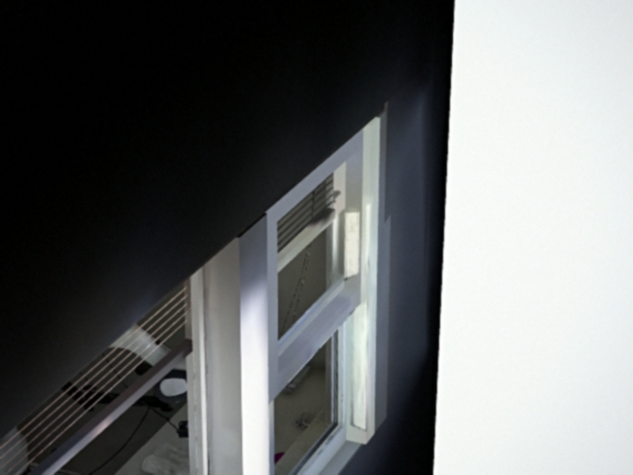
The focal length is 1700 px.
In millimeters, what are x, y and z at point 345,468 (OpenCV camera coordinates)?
(75, 591, 4349)

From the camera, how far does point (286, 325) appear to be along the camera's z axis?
194.45 inches

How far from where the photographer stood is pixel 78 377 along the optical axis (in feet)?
17.504

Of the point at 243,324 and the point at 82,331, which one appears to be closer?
the point at 82,331

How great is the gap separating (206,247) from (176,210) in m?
0.174

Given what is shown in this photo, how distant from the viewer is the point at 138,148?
2981 mm

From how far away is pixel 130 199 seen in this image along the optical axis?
2.983 m

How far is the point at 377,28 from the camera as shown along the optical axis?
13.090 ft

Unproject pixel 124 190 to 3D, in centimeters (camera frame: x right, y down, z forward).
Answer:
(-33.5, -8.2, 295.6)

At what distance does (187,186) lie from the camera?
10.461 feet

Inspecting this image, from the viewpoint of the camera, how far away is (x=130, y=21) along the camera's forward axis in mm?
2901

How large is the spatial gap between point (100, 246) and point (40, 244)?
20.3 centimetres

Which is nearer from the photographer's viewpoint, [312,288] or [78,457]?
[312,288]

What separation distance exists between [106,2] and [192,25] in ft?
0.570

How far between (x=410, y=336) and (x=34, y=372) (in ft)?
6.631

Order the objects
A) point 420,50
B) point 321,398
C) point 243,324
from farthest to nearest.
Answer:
point 321,398, point 420,50, point 243,324

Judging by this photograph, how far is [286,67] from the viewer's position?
352.7 centimetres

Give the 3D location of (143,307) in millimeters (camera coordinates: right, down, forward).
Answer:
(-316, 127, 3108)

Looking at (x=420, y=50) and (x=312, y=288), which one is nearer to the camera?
(x=420, y=50)

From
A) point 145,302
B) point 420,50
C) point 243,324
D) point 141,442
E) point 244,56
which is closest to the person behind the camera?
point 145,302

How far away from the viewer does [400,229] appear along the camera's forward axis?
4411 mm

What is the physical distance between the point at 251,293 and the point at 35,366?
87.7cm

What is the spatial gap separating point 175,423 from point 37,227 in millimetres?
2033
